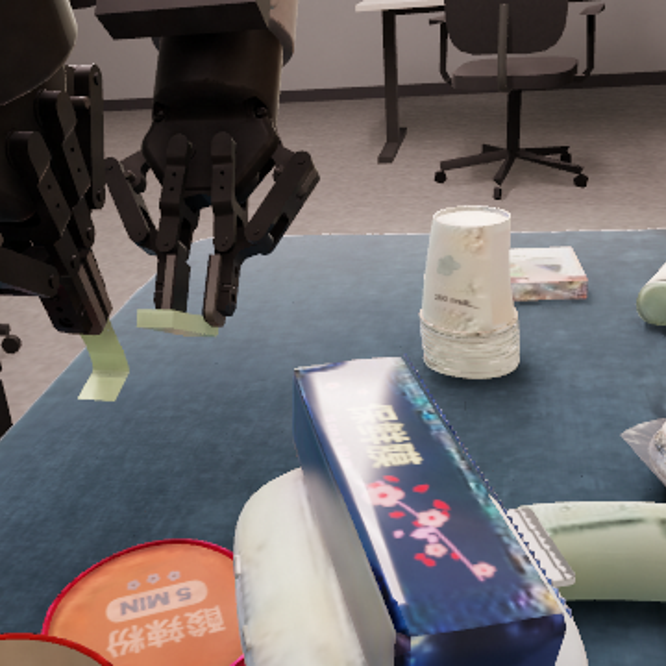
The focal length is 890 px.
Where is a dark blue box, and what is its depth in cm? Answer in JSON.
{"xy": [428, 604], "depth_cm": 24.4}
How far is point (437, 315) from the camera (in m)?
0.67
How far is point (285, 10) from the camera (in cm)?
52.3
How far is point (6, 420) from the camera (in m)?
0.77
